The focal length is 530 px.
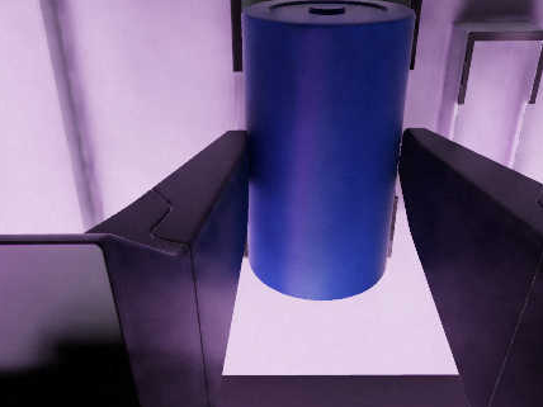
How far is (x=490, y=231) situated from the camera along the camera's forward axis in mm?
75

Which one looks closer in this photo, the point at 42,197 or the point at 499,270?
the point at 499,270

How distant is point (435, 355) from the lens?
18.1cm

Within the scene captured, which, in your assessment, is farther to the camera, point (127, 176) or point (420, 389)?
point (420, 389)

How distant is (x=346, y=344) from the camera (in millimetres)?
178

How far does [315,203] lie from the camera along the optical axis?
0.342ft

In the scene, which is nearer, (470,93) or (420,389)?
(470,93)

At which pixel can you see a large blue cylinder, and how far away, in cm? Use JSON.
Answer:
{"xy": [317, 217], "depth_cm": 10.6}

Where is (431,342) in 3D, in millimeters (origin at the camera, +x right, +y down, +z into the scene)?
(53, 46, 178)

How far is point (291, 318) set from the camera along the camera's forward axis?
17.3 centimetres

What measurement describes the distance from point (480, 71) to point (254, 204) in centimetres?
6.9

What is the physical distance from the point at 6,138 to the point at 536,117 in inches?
5.36

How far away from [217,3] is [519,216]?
8.8 cm

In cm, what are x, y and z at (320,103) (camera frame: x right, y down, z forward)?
(0.9, -1.8, 9.5)

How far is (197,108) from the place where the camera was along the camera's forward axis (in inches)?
5.49

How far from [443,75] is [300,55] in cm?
5.9

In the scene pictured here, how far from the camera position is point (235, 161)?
0.295 feet

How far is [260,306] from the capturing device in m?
0.171
